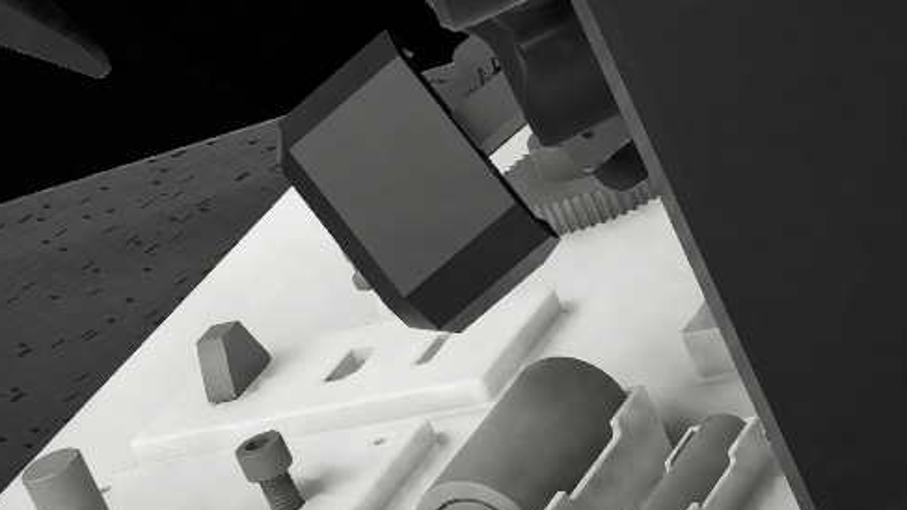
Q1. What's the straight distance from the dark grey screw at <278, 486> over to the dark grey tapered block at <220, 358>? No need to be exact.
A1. The distance separating the dark grey screw at <278, 486> and the dark grey tapered block at <220, 358> is roughly 4 inches.

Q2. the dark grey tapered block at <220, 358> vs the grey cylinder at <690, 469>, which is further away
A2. Measured from the camera, the farther of the dark grey tapered block at <220, 358> and the grey cylinder at <690, 469> is the dark grey tapered block.

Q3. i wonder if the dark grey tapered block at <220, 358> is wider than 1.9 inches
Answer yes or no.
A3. no

